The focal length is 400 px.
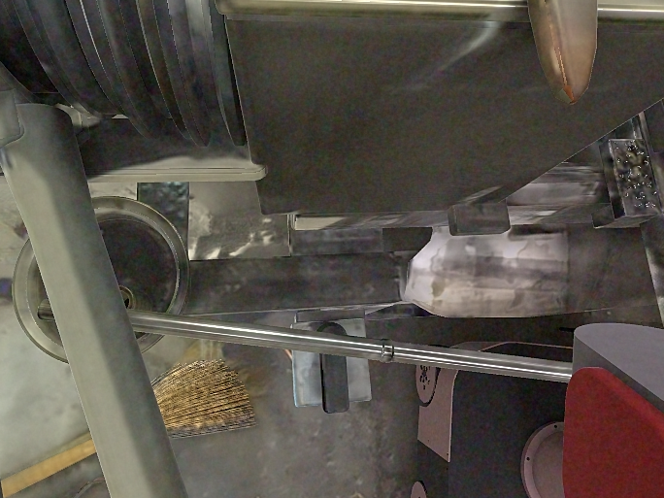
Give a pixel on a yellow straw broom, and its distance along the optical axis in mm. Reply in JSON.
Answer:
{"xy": [171, 403], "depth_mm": 965}

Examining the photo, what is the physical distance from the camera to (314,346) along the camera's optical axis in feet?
0.78

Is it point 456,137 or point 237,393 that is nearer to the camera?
point 456,137

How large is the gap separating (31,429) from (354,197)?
1094 millimetres

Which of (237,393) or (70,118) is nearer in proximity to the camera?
(70,118)

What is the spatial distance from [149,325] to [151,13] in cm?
16.3

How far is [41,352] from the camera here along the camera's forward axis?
3.214 ft

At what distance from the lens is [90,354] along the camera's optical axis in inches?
6.31

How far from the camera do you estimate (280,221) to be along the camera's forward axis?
44.17 inches

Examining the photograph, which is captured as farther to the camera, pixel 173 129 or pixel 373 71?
pixel 173 129

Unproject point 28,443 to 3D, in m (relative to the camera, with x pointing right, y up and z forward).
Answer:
(-0.712, -0.456, 0.934)

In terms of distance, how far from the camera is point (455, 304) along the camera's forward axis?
1.336 ft

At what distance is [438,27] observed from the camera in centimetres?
12.0

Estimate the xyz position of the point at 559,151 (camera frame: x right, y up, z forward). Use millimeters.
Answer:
(120, 51, 212)

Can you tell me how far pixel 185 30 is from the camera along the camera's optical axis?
5.92 inches

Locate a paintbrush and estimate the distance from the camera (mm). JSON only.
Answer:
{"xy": [570, 45], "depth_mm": 103}

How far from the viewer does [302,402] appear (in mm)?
419

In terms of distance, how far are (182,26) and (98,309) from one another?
11.6 centimetres

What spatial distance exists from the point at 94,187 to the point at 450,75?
1.17 m

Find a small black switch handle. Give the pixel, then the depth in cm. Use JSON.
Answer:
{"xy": [330, 389], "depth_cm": 38.9}
